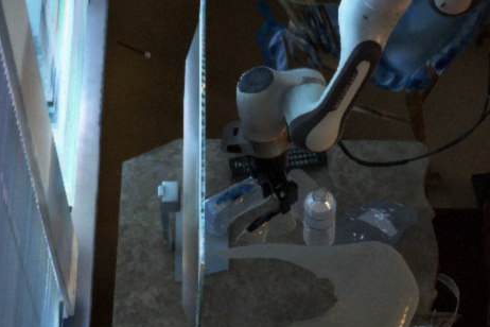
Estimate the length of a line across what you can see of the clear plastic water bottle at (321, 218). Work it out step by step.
Actual size ≈ 6.1 cm
Endpoints: (304, 218), (335, 219)
Size in the image = sqrt((335 - 304)^2 + (219 - 218)^2) = 31 px
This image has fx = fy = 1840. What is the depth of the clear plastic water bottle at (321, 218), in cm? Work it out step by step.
Depth = focal length * actual size / size in the image = 1840 * 6.1 / 31 = 362.1 cm
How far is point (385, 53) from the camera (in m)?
4.16
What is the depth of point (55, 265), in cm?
361.4
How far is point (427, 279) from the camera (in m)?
3.76
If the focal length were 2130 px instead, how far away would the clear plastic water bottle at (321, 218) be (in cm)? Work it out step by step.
Depth = focal length * actual size / size in the image = 2130 * 6.1 / 31 = 419.1 cm
